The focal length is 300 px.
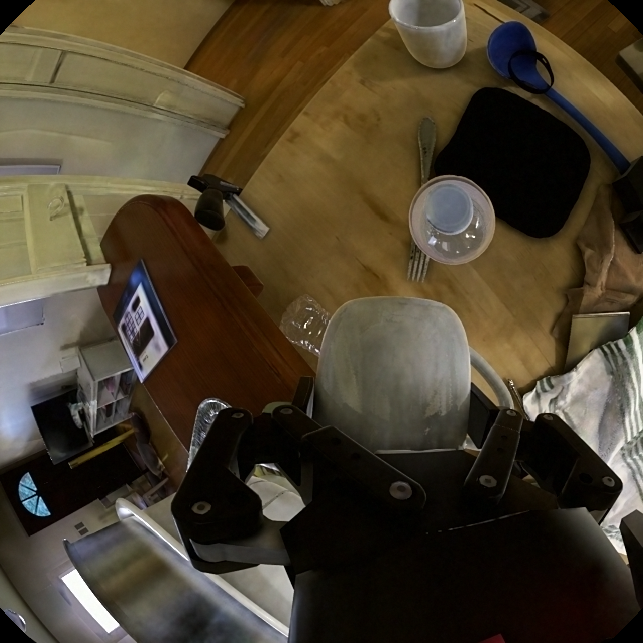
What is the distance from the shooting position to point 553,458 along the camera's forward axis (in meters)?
0.093

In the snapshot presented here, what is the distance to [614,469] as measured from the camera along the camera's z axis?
23.9 centimetres

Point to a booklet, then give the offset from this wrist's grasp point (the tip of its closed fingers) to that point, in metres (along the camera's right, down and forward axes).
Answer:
(143,345), offset (-0.299, -0.002, 0.216)

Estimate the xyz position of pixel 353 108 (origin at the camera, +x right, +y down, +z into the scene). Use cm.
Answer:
(4.4, -28.8, 32.9)

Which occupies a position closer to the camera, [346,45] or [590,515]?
[590,515]

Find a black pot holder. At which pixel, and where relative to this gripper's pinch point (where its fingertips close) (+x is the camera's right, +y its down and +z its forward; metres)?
[495,131], offset (0.162, -0.256, 0.085)

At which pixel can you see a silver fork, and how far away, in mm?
[429, 137], 295 mm

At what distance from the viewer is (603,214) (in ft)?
0.691

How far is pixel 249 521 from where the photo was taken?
2.33 inches

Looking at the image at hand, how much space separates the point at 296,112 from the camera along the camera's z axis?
4.235ft

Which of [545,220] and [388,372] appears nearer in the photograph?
[388,372]

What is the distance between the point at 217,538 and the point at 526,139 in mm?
409

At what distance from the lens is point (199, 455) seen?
0.078 meters

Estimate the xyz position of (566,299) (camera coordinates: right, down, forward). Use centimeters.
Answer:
(28.7, -2.6, 26.4)

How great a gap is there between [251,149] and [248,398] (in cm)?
160.6

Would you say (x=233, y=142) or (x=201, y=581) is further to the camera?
(x=233, y=142)

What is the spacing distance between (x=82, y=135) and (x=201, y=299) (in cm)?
144.0

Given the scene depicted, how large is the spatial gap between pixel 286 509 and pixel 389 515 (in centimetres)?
19.8

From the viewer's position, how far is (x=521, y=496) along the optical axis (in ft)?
0.206

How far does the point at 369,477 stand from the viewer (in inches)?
2.74
